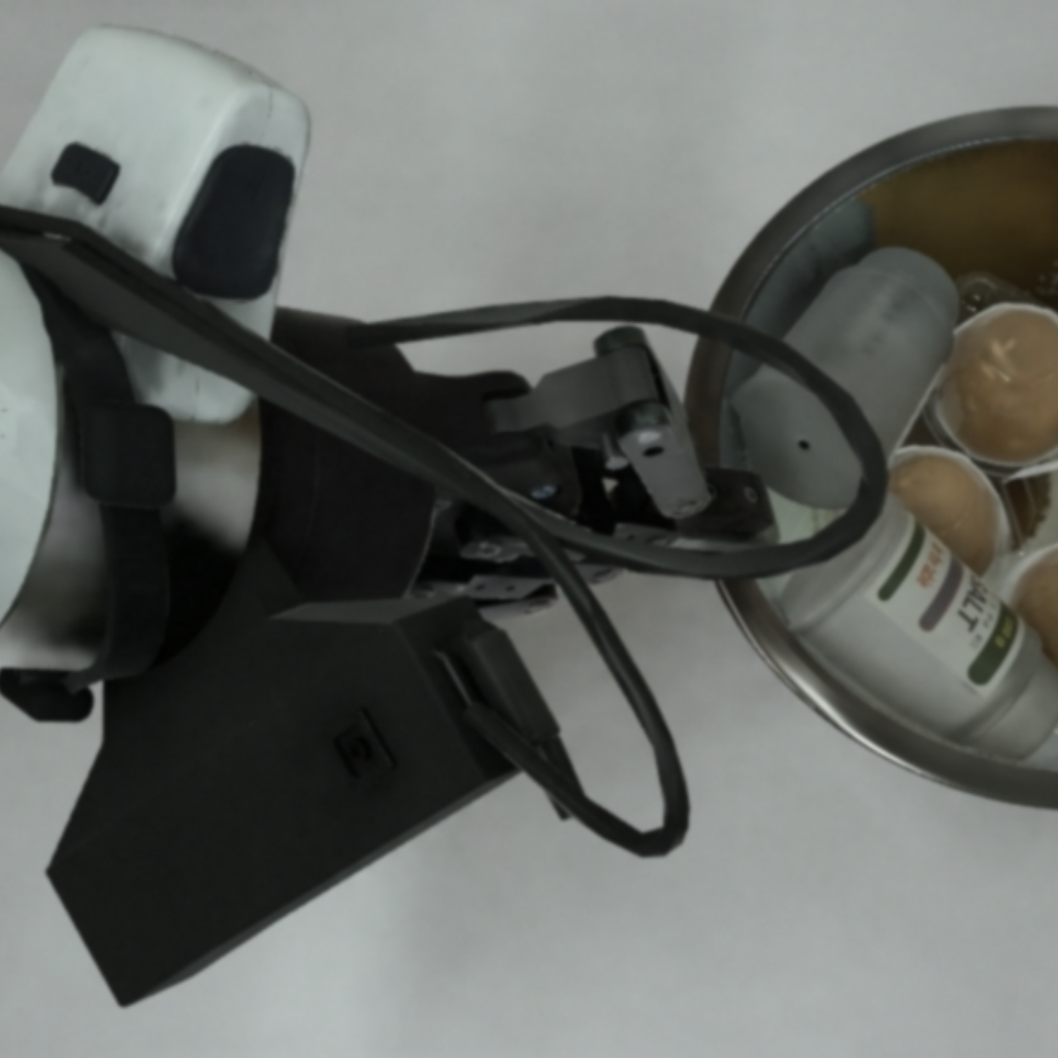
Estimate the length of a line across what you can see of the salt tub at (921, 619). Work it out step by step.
True span: about 4.0 cm
Edge pixels: (876, 701), (987, 587)
Apparent span = sqrt((987 - 876)^2 + (701 - 587)^2) = 159 px
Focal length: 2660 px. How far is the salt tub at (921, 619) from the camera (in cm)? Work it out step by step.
Depth = focal length * true span / apparent span = 2660 * 4.0 / 159 = 66.9 cm
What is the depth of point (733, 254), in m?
0.85
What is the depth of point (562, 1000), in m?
0.76
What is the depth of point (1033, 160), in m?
0.71
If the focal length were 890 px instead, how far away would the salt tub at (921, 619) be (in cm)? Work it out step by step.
Depth = focal length * true span / apparent span = 890 * 4.0 / 159 = 22.4 cm
